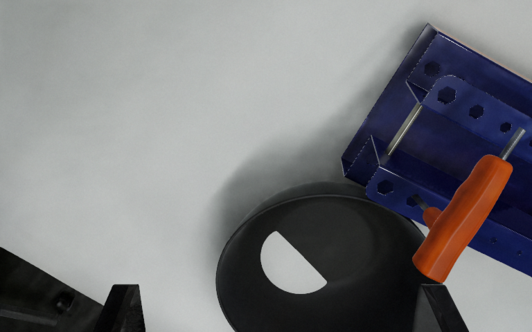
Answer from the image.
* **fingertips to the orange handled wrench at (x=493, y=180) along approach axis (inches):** 3.6
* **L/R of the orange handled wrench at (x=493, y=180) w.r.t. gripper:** right
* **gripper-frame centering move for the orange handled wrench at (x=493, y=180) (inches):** right by 4.4 / down by 0.5
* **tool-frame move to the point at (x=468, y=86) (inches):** right by 4.5 / up by 0.7 / forward by 6.0
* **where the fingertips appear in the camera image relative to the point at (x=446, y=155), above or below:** below
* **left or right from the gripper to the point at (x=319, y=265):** right
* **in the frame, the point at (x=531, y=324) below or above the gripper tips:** below
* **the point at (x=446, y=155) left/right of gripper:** right
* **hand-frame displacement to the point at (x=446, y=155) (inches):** right by 5.5 / down by 2.5 / forward by 9.1
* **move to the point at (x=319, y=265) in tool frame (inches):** right by 1.7 / down by 6.8 / forward by 9.2
